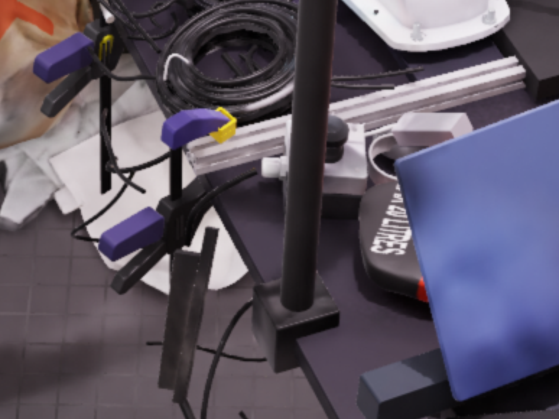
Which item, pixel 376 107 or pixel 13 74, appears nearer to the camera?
pixel 376 107

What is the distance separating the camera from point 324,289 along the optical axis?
93.14 inches

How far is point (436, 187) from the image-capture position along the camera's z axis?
2.047 m

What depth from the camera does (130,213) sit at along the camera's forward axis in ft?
11.573

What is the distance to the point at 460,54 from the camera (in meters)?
2.607

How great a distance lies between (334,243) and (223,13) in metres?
0.310

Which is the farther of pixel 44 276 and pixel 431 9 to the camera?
pixel 44 276

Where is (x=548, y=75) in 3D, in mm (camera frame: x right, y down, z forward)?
(273, -136, 2562)

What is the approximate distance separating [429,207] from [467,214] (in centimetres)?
3.7

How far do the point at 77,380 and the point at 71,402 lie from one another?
0.037m

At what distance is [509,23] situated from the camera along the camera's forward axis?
2.615m

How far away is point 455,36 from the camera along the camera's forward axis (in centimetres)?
258.2

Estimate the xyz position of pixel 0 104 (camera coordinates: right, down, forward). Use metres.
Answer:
(-0.380, -0.143, 3.442)

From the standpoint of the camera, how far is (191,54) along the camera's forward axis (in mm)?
2569

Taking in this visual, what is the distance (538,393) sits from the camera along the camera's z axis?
7.112 ft

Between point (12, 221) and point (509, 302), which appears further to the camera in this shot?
point (12, 221)

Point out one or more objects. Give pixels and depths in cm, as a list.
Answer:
- blue laptop (501, 230): 208.3 cm

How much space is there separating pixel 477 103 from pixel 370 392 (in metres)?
0.568
